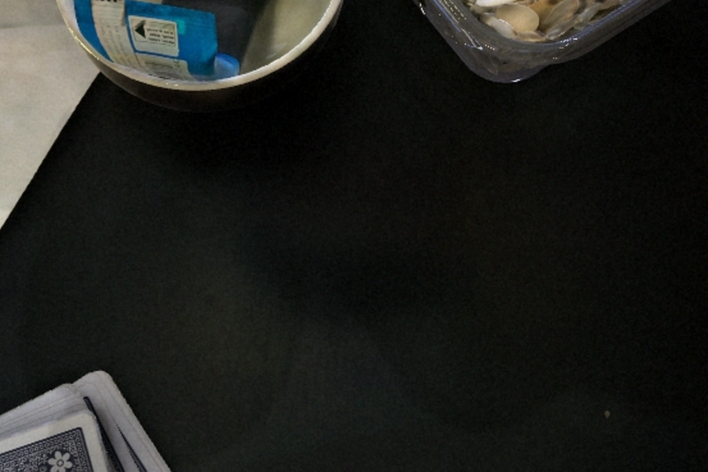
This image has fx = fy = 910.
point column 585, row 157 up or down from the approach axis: down
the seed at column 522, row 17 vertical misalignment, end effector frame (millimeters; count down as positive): +56
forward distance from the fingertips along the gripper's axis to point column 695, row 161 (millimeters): 284
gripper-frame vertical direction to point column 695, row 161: down
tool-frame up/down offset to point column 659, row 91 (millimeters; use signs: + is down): +97
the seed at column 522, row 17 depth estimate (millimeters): 367
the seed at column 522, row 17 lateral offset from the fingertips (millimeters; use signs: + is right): +86
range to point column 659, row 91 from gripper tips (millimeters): 360
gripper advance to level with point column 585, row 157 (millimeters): 285
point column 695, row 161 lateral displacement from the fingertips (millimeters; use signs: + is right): +167
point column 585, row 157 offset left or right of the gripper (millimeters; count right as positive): +120
